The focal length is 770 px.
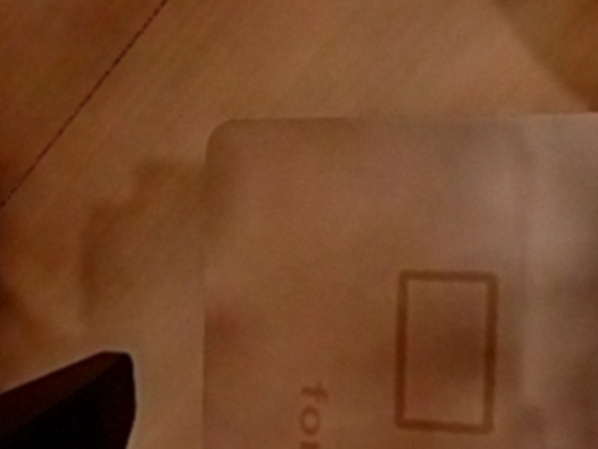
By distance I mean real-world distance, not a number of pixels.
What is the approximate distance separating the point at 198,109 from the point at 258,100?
1.3 cm

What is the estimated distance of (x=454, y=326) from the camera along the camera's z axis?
0.329ft

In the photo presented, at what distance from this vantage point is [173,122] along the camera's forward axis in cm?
16.2

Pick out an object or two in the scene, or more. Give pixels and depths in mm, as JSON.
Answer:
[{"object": "rectangular block", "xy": [408, 398], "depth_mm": 102}]

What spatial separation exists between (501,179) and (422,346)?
0.024 meters

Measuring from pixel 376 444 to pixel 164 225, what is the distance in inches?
2.99

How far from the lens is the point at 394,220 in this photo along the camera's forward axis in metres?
0.103

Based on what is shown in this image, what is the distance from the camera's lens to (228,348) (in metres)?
0.110

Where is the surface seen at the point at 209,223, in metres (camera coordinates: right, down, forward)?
(-0.013, 0.000, 0.112)

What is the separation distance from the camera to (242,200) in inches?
4.34

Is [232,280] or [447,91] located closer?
[232,280]

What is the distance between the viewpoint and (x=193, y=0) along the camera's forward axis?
0.530ft

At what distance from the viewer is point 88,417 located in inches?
3.71

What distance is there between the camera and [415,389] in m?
0.101

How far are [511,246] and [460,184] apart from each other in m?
0.011

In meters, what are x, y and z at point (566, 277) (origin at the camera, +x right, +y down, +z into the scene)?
(0.034, 0.007, 0.096)
